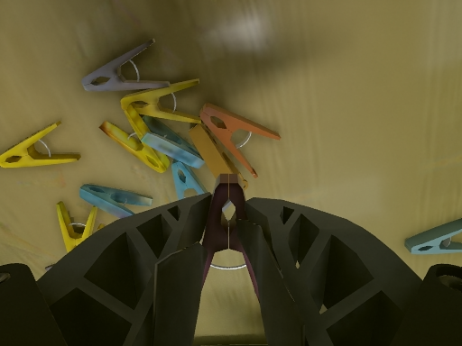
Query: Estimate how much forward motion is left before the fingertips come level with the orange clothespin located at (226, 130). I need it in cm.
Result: 11.7 centimeters
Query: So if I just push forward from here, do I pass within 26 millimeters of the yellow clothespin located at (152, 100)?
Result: no
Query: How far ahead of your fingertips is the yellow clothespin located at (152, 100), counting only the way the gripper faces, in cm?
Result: 11.3 centimeters
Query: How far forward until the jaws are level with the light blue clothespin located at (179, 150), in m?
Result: 0.109 meters
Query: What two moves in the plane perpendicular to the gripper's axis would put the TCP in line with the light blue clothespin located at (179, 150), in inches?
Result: left 1.4 inches, down 0.4 inches
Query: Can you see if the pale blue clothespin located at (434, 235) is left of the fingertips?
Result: no
